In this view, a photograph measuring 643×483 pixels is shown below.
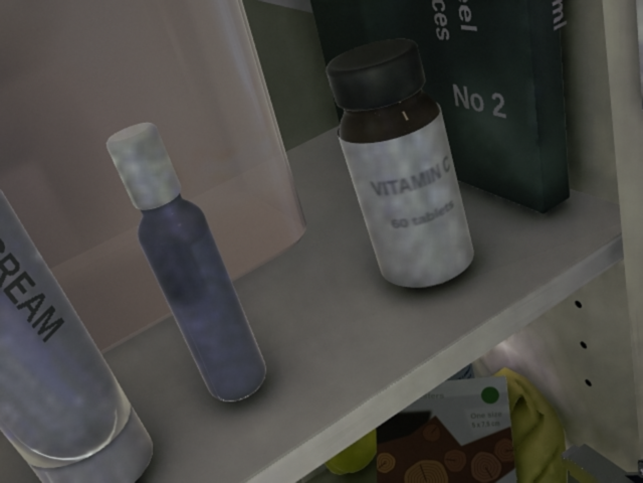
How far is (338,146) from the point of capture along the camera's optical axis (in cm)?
51.2

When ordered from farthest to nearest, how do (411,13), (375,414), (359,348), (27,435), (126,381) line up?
(411,13), (126,381), (359,348), (375,414), (27,435)

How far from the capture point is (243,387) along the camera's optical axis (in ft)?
0.94

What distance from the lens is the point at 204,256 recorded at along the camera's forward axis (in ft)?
0.86

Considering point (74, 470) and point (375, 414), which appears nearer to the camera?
point (74, 470)

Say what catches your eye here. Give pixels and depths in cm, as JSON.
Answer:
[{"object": "small blue bottle", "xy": [209, 284], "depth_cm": 26.5}]

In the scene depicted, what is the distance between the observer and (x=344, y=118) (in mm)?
299

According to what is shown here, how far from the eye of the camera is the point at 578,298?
406 mm

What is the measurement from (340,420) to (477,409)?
24.4 centimetres

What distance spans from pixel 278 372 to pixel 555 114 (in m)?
0.18

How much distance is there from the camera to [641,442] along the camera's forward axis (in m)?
0.38

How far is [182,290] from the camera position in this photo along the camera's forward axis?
26.2cm

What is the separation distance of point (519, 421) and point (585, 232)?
0.21 metres

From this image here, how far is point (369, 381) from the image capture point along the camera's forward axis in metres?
0.28

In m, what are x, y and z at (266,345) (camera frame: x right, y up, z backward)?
(-0.026, -0.049, -0.324)

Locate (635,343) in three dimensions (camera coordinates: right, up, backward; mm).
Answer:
(158, -51, -343)

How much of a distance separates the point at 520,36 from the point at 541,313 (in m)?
0.12

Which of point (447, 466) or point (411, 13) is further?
point (447, 466)
